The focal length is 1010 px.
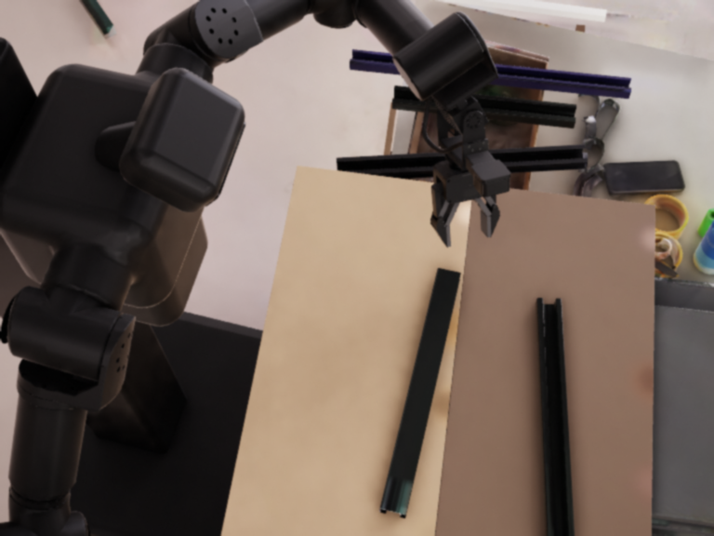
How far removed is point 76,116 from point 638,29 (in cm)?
226.1

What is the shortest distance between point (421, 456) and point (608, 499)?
278mm

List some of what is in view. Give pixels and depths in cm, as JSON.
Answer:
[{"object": "black profile", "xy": [522, 158], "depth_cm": 180.3}, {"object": "black phone", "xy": [670, 171], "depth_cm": 199.5}, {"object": "dark purple profile", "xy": [593, 85], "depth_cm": 184.7}]

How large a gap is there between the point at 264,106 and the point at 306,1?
1.478 meters

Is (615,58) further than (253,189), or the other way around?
(253,189)

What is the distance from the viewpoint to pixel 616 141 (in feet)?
6.701

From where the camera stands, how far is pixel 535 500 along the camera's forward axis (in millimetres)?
1473

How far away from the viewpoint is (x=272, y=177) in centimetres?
288.4

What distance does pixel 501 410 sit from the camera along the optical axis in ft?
5.045

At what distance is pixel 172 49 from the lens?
1.349m

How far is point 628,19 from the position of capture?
3.120 meters

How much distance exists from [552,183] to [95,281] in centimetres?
107.9

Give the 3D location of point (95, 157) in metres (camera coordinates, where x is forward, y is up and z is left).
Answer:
(1.246, 0.136, 0.323)

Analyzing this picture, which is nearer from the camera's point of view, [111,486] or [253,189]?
[111,486]

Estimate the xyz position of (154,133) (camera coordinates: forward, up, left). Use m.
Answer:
(1.134, 0.151, 0.227)

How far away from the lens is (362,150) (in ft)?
9.576

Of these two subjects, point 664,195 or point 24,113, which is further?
point 664,195

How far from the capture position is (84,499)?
88.16 inches
